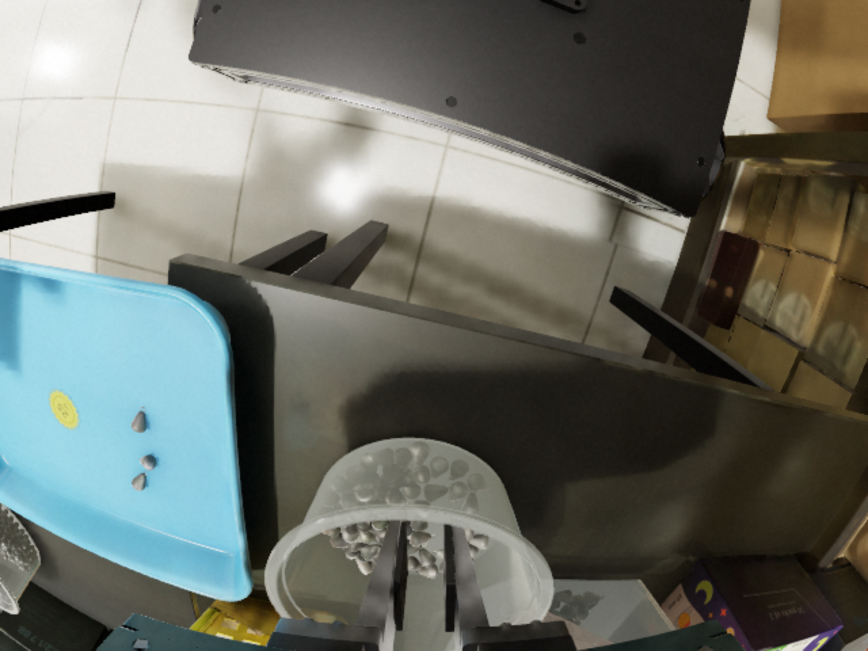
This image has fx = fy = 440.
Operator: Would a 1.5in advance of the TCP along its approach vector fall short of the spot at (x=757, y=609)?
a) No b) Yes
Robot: a)
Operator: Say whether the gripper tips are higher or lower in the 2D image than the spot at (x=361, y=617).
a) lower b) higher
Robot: b)
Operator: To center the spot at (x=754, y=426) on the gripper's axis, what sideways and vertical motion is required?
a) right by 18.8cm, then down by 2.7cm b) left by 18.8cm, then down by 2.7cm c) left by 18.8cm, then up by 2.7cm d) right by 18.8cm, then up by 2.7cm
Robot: d)
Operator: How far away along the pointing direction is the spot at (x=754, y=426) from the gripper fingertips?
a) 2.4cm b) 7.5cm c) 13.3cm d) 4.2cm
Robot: d)
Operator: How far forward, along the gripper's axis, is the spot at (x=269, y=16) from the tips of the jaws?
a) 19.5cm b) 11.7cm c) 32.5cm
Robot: a)
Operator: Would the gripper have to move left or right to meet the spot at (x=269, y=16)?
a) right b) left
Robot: b)
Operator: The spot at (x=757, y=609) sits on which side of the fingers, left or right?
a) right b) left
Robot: a)
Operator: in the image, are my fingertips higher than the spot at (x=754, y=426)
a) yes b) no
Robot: b)
